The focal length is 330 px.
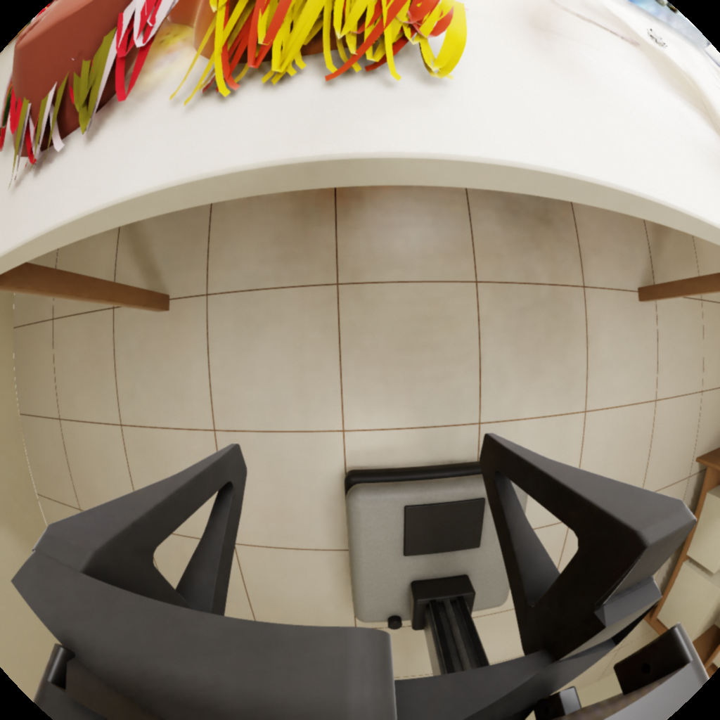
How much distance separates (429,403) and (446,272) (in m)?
0.365

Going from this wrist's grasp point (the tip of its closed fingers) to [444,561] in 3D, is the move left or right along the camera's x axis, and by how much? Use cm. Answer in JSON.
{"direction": "right", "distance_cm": 21.5}

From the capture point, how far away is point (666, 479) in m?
0.883

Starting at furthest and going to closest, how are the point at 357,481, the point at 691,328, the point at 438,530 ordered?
1. the point at 691,328
2. the point at 357,481
3. the point at 438,530

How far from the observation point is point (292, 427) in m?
0.889

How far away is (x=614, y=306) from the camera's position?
33.68 inches

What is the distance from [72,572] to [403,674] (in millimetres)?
1633

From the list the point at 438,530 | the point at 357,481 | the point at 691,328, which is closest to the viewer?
the point at 438,530

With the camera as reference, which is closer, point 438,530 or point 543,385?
point 438,530

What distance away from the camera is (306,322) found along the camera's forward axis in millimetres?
874

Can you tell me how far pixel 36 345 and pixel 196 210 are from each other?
95.0 cm

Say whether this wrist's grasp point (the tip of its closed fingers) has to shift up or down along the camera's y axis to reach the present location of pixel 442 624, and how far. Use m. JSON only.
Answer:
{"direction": "down", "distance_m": 0.551}

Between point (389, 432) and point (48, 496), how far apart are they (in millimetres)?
1606

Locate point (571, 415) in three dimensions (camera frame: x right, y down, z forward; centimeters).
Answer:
(67.4, 17.8, 87.6)

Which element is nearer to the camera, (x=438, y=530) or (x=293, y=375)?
(x=438, y=530)

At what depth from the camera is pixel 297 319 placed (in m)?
0.874

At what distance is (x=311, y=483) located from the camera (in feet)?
2.940

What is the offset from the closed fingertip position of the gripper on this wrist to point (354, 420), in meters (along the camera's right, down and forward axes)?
(-0.015, 0.133, 0.771)

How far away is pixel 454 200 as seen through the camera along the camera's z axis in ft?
2.788

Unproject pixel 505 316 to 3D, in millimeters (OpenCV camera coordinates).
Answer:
(418, -126, 865)

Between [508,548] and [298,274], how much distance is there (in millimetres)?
864

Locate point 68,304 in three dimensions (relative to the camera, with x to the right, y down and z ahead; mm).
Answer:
(-1113, -214, 882)

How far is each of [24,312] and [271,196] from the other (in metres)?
1.264

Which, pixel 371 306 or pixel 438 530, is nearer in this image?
pixel 438 530

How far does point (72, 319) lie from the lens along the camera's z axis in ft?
2.901

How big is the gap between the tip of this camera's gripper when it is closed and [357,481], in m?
0.731

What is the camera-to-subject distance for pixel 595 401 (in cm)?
87.2
